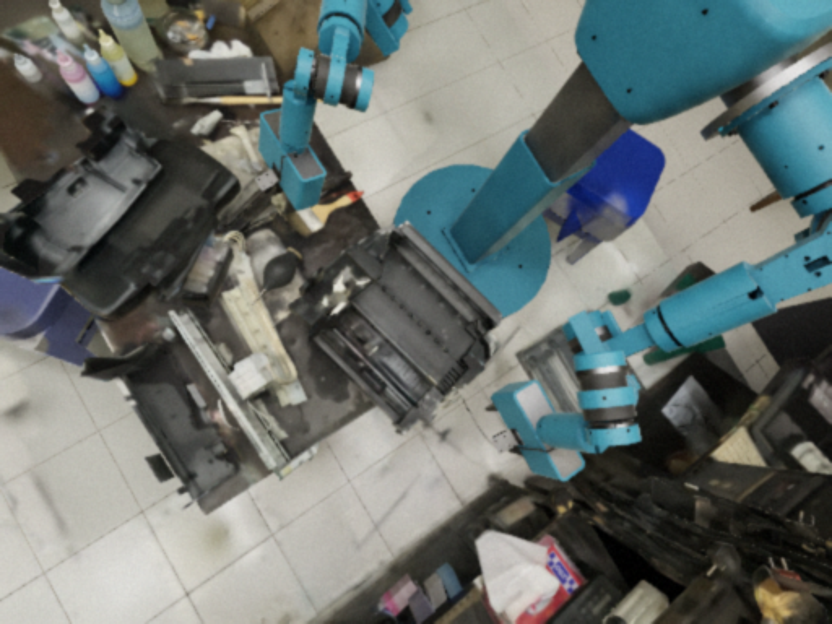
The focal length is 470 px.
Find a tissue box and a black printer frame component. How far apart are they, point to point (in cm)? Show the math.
Tissue box: at (512, 595), depth ~ 94.8 cm
Black printer frame component: at (413, 304), depth ~ 99.2 cm
Offset in the image plane ~ 62.7 cm
Depth offset = 99.2 - 94.8 = 4.4 cm
Total distance = sqrt(offset in the image plane**2 + depth offset**2) = sqrt(62.7**2 + 4.4**2) = 62.9 cm
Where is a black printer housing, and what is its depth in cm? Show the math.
Pixel: (192, 194)
Opposite edges: (105, 318), (204, 151)
Span in the image = sqrt((204 - 105)**2 + (318 - 151)**2) = 194 px
True span ~ 36.4 cm
Depth = focal length * true span / span in the image = 470 * 36.4 / 194 = 88.2 cm
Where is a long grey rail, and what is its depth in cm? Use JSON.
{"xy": [236, 384], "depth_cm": 83.6}
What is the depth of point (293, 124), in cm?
68.2
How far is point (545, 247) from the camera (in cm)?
161.6
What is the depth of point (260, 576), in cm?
148.1
